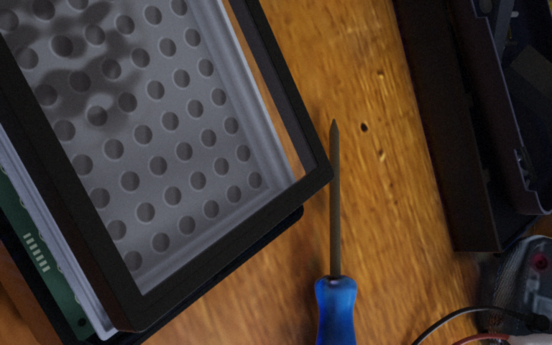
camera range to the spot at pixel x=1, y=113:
120 mm.
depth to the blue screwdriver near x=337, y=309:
245 mm.
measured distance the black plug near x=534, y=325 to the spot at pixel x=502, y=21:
179 mm.
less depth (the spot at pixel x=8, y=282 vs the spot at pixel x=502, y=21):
The spot at pixel x=8, y=282.
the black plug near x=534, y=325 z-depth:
315 mm.
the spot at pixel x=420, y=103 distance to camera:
323 mm.
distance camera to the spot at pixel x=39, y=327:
155 mm.
